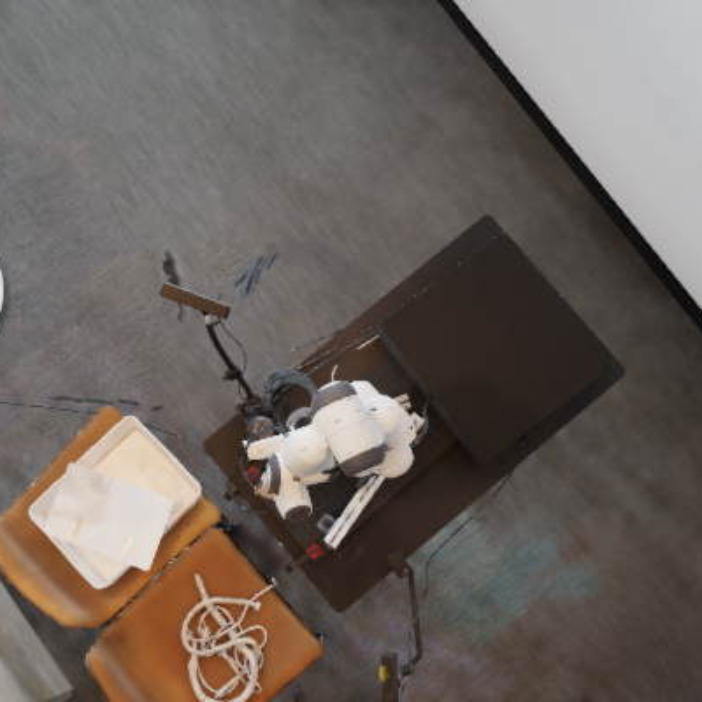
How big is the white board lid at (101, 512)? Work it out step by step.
Real size ~ 29.5 cm
Edge pixels: (56, 496), (161, 535)
Size in pixels = sqrt((161 - 56)**2 + (535 - 496)**2) = 112 px
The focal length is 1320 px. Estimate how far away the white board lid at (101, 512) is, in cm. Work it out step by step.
Distance = focal length * real size / size in pixels = 1320 * 29.5 / 112 = 347.7 cm
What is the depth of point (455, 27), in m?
4.673
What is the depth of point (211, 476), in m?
4.354
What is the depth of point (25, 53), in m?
4.642
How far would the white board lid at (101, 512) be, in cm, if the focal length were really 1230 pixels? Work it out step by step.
Distance = focal length * real size / size in pixels = 1230 * 29.5 / 112 = 324.0 cm
